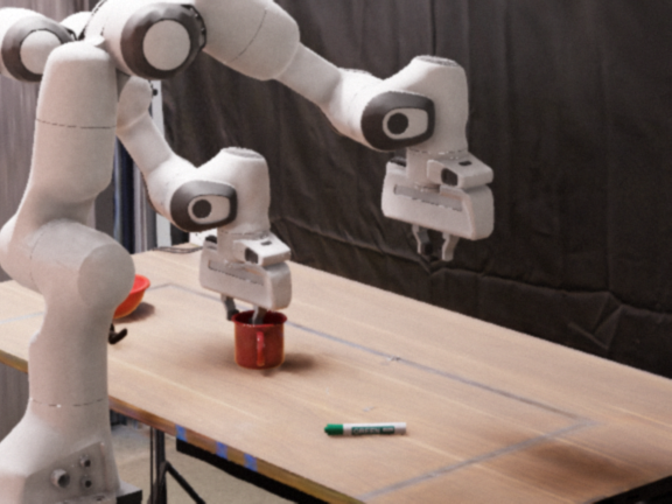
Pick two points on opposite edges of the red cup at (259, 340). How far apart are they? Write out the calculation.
True size ~ 8.2 cm
Edge pixels: (234, 340), (284, 340)
Apparent size = 284 - 234 = 50 px
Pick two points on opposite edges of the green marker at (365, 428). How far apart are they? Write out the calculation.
True size ~ 9.5 cm
Edge pixels: (343, 429), (405, 428)
Apparent size = sqrt((405 - 343)**2 + (429 - 428)**2) = 62 px
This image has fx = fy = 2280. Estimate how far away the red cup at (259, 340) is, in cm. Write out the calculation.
Distance = focal length * true size / apparent size = 2280 * 8.2 / 50 = 373.9 cm
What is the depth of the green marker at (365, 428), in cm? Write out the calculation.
Distance = focal length * true size / apparent size = 2280 * 9.5 / 62 = 349.4 cm
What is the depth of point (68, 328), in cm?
309.9
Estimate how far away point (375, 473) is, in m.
3.298
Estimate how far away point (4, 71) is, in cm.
352.3
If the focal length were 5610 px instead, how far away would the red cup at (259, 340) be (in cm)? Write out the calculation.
Distance = focal length * true size / apparent size = 5610 * 8.2 / 50 = 920.0 cm
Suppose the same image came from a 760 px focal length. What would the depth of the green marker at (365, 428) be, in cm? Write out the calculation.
Distance = focal length * true size / apparent size = 760 * 9.5 / 62 = 116.5 cm
